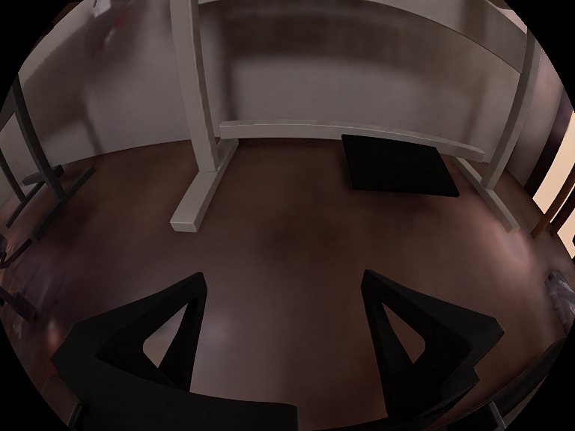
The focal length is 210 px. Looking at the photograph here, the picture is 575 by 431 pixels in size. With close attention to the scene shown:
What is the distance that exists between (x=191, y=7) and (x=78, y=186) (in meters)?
0.797

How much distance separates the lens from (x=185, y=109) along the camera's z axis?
15.41 inches

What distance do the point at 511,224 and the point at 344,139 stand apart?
0.585 m

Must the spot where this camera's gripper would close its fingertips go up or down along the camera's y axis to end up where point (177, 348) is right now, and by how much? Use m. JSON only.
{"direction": "down", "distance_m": 0.028}

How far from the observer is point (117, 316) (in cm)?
4.8

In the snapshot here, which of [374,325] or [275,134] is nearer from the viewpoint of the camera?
[374,325]

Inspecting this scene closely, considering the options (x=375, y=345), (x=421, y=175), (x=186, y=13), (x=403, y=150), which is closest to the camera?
(x=375, y=345)

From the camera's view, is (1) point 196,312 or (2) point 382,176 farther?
(2) point 382,176

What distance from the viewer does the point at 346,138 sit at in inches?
19.28

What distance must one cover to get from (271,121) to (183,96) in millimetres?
228

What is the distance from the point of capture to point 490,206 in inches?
18.16

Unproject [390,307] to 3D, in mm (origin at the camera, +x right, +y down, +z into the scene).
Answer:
(44, 39, 76)

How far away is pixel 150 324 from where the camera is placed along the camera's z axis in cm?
5.6

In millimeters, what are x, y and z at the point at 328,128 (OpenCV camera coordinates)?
(102, -219, 490)

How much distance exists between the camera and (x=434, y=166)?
17.56 inches

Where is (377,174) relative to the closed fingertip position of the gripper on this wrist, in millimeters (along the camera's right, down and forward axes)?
(199, -125, 315)

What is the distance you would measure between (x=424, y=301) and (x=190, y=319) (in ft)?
0.343

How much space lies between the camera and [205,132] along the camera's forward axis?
0.434 metres

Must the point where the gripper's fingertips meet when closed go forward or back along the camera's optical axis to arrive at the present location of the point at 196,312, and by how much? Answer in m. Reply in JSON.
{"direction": "back", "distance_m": 0.017}

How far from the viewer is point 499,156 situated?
40.8cm

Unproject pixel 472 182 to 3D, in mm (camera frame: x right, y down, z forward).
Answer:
(674, -119, 553)

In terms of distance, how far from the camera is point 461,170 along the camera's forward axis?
60.8cm

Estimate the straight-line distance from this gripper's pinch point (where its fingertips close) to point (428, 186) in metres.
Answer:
0.457

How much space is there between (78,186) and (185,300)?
951 millimetres

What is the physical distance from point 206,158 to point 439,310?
52.9 centimetres

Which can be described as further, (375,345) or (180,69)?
(180,69)

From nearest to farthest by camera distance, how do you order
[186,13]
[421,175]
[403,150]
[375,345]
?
[375,345], [186,13], [421,175], [403,150]
